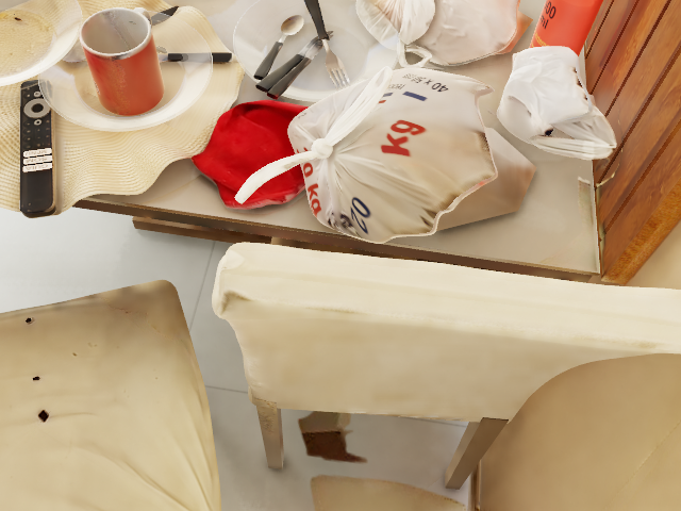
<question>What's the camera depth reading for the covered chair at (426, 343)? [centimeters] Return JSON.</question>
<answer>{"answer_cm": 77.5}</answer>
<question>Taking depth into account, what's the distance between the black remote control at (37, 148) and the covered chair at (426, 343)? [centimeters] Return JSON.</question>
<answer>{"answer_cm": 51.5}</answer>
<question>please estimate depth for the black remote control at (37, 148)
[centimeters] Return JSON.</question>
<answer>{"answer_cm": 82.2}</answer>
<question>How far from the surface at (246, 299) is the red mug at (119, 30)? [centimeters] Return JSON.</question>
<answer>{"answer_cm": 48.6}</answer>
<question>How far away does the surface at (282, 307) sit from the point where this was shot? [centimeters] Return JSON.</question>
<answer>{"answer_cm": 55.1}</answer>
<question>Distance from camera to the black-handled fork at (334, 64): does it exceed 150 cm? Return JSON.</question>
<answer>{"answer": false}</answer>
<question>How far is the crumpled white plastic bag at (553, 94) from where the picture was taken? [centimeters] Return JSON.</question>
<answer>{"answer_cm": 79.2}</answer>
